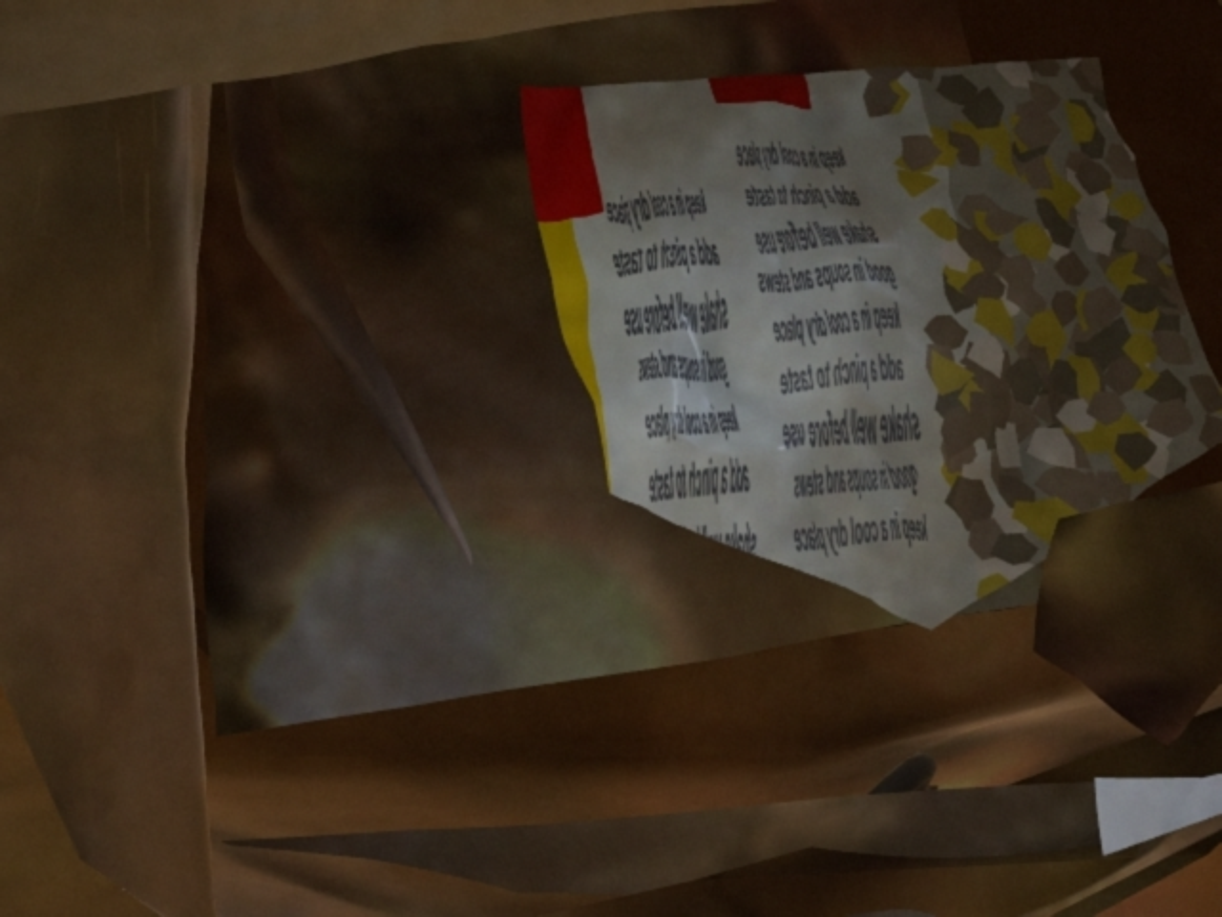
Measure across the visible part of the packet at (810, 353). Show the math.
True size ≈ 12.3 cm
Opposite edges: (574, 366), (1196, 332)
Size in pixels = √((1196 − 574)² + (366 − 332)²) = 623 px
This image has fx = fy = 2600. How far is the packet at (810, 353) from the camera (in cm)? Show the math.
Depth = focal length × true size ÷ size in pixels = 2600 × 12.3 ÷ 623 = 51.3 cm
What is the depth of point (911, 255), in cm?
49.4
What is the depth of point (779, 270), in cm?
49.0
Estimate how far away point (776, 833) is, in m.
0.426
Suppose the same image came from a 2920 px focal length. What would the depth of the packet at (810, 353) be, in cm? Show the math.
Depth = focal length × true size ÷ size in pixels = 2920 × 12.3 ÷ 623 = 57.7 cm
